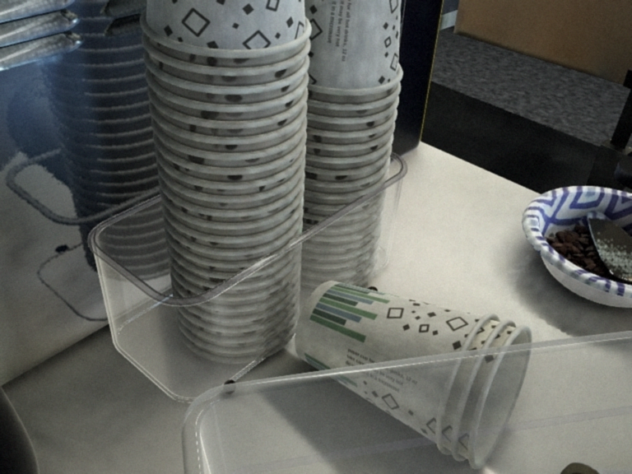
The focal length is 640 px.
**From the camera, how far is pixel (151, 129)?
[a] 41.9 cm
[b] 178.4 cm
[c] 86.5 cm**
[a] 41.9 cm

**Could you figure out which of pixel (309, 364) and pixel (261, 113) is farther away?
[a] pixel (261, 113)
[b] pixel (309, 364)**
[b] pixel (309, 364)

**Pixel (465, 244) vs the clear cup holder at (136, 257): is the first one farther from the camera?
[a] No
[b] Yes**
[b] Yes

